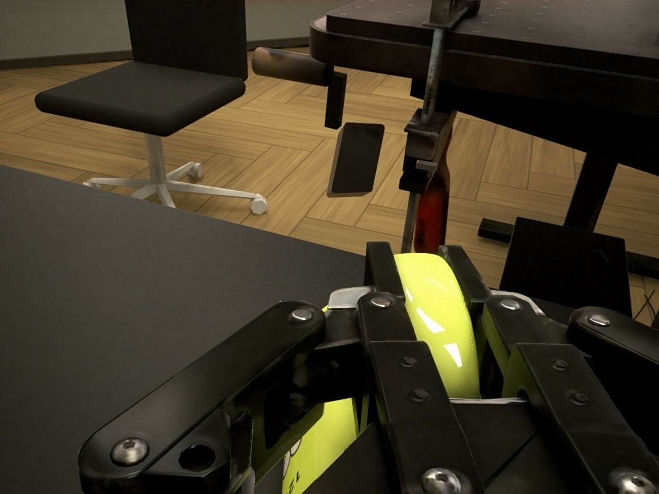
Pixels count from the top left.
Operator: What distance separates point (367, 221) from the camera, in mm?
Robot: The camera sees point (367, 221) at a depth of 1937 mm.
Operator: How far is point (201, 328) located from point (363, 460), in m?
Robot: The actual distance between point (201, 328) and point (363, 460) is close to 0.234 m.
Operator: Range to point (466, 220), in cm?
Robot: Point (466, 220) lies at roughly 197.0 cm from the camera.
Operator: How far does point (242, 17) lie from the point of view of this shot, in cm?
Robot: Point (242, 17) lies at roughly 167.3 cm from the camera.
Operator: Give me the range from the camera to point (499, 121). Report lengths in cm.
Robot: The camera is separated from point (499, 121) by 41.6 cm.
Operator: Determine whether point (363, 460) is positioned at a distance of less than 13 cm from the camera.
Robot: Yes.
